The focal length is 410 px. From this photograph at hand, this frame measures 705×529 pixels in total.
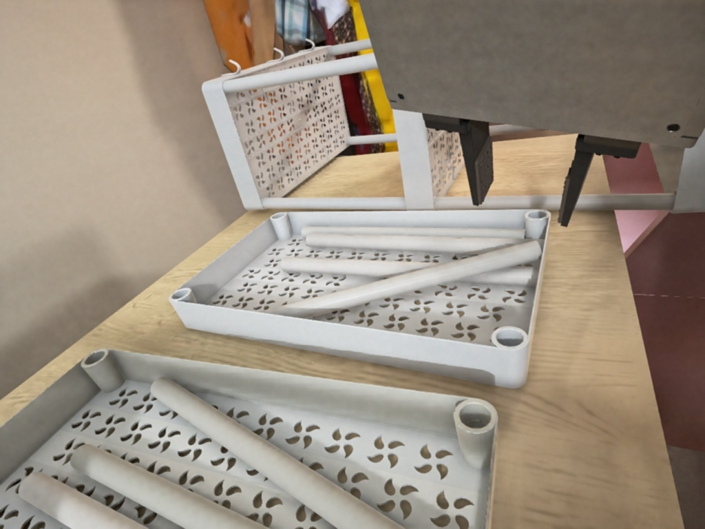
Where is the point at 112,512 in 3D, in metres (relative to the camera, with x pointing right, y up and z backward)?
(-0.139, -0.143, -0.236)

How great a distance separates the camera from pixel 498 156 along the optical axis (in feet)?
2.136

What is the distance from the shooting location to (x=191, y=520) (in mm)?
221

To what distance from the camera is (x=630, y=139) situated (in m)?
0.184

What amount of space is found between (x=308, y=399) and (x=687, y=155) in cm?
39.7

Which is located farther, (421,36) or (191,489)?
(191,489)

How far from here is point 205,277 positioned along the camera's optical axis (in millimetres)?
445

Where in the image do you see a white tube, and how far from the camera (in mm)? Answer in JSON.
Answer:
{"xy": [415, 244], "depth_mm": 430}

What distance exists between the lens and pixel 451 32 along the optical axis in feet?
0.598

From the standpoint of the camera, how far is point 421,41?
0.636ft

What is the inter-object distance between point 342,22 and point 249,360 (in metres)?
0.889

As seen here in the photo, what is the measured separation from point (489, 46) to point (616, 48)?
0.160 feet

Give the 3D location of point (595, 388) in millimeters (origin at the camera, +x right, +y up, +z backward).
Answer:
(152, -78, -256)

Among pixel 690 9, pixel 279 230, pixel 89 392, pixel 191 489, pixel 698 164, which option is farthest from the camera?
pixel 279 230

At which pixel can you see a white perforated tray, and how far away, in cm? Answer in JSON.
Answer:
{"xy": [204, 291], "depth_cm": 44.4}

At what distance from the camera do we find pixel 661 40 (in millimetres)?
145

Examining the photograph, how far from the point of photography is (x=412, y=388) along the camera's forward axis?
0.946ft

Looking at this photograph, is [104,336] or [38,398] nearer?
[38,398]

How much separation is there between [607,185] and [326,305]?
1.215ft
